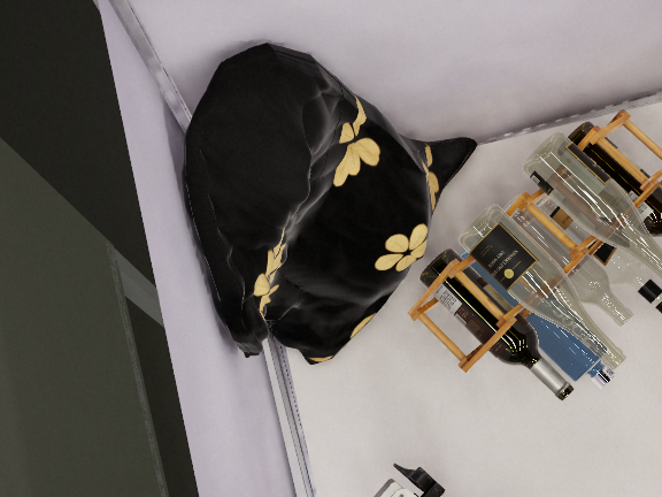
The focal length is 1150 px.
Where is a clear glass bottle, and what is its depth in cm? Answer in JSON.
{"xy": [577, 175], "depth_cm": 172.0}
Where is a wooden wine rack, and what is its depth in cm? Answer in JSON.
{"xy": [457, 267], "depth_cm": 173.9}
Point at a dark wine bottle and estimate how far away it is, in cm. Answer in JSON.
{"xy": [515, 341], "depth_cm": 175.5}
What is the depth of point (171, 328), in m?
1.104
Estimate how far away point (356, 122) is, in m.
1.661
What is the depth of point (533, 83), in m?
1.867
